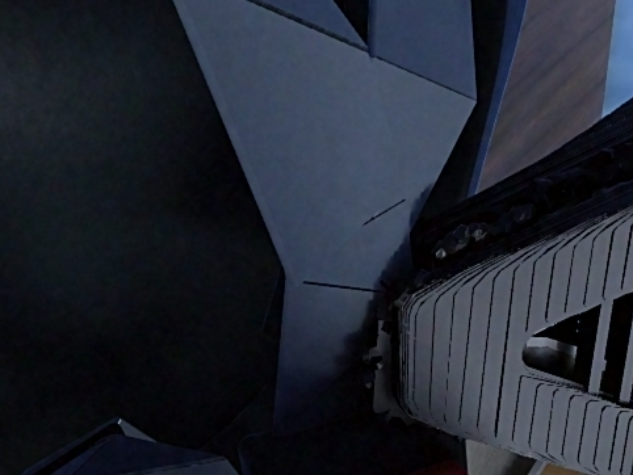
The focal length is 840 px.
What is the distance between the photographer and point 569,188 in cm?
10.2

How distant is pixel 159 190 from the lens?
0.678 ft

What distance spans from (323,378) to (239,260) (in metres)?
0.115

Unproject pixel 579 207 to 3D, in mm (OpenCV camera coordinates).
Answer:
(30, -3, 92)

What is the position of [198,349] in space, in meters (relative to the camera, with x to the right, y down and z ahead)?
(-0.027, 0.027, 0.204)

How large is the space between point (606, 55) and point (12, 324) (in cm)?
53.6

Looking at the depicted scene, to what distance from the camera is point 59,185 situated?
0.204m

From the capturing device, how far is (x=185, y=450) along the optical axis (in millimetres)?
147

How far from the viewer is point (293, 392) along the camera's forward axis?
0.298 ft

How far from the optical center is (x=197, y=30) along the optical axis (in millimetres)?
66

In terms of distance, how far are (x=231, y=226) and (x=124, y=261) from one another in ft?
0.087

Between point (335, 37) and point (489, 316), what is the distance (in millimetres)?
33

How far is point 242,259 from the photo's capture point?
0.206 metres

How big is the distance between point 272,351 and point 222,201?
0.038 metres

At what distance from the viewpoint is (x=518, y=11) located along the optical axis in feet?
0.521

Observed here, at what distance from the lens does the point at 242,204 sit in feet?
0.674

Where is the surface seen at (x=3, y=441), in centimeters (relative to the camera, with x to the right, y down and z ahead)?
(-6.7, 4.5, 19.3)
